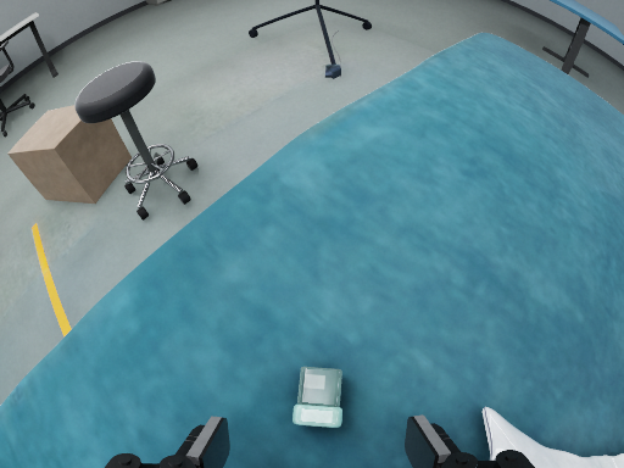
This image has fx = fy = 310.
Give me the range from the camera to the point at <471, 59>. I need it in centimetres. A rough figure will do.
Somewhere near 40 cm.

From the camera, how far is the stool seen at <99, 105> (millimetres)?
It's about 698 mm away.

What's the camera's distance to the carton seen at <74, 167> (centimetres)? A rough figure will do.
Close to 101 cm.

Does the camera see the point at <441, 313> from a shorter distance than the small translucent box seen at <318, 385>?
No.

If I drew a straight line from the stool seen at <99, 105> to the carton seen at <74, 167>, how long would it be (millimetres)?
The distance is about 491 mm.

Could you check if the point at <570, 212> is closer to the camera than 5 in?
No.

